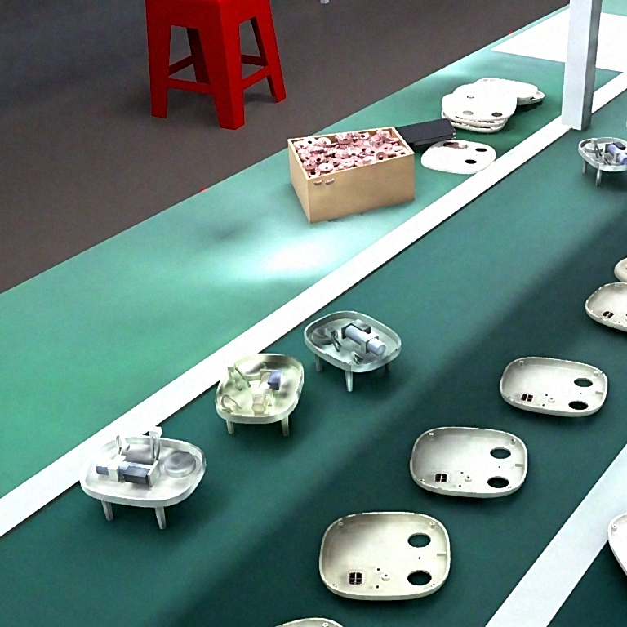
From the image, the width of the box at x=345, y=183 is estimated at 0.2m.
